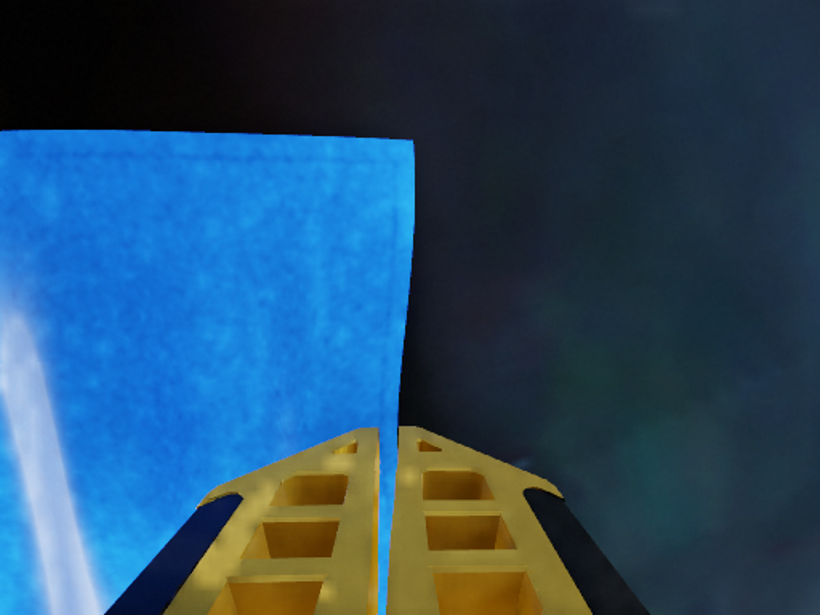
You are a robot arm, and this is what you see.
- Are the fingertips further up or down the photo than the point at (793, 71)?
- Down.
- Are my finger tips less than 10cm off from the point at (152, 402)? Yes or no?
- Yes.
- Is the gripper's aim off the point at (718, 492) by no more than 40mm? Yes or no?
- No.
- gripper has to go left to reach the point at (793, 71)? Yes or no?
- No.
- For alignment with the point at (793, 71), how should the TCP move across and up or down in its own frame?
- Right 9.6cm, then up 7.4cm.
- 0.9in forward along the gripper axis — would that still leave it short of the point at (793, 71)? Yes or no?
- Yes.
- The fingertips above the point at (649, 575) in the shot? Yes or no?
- Yes.
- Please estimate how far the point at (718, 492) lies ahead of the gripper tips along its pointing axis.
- About 0.5cm.
